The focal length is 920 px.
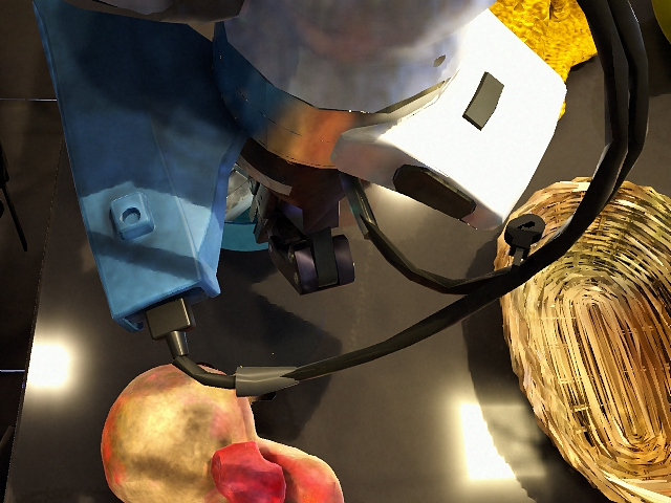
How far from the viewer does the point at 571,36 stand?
0.734 m

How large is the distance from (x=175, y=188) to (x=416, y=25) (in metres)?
0.113

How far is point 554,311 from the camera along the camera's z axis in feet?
1.997

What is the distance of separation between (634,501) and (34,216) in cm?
143.8

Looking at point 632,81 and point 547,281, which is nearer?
point 632,81

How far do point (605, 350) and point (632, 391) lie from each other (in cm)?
3.1

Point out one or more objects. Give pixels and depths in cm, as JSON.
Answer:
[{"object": "wicker basket", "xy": [520, 330], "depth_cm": 55.2}]

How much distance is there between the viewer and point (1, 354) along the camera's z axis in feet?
5.110

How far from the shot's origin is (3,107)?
72.84 inches

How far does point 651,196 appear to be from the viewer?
1.979ft

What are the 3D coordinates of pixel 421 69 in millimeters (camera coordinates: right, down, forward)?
(27, -57, 287)

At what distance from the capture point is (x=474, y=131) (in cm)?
32.0

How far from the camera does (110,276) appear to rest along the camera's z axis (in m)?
0.316

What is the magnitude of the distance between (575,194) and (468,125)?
0.306 meters

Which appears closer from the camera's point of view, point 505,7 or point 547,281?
point 547,281

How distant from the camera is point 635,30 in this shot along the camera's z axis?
190 millimetres

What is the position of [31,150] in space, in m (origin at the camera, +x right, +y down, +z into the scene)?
(-0.591, -0.197, 1.797)

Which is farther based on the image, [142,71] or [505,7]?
[505,7]
